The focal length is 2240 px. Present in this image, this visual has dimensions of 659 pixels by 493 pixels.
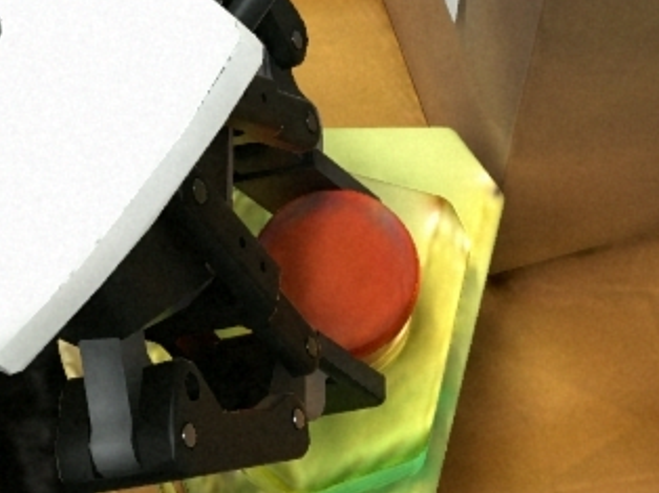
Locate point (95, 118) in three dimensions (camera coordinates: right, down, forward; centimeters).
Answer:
(-3.3, -1.8, 31.6)

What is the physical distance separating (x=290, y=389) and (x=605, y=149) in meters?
0.127

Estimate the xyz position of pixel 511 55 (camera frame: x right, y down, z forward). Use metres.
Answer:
(0.042, -0.044, 0.522)

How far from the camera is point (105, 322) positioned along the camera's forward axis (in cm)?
42.4

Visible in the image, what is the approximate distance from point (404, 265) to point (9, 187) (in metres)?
0.201

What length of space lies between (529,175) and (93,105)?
26.2 centimetres

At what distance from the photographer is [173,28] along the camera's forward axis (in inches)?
12.47

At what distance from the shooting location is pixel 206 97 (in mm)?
321

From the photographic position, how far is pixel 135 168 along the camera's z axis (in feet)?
1.045

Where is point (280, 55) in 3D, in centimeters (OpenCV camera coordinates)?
(-1.1, -4.2, 49.6)

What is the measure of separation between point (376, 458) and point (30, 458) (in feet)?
0.395

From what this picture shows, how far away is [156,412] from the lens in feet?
1.385

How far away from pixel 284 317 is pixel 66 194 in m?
0.157

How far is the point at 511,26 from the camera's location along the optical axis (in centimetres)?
51.4

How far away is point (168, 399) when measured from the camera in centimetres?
42.2

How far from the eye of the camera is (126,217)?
322mm

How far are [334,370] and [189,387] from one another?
0.229 feet

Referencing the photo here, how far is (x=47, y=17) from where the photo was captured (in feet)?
1.053
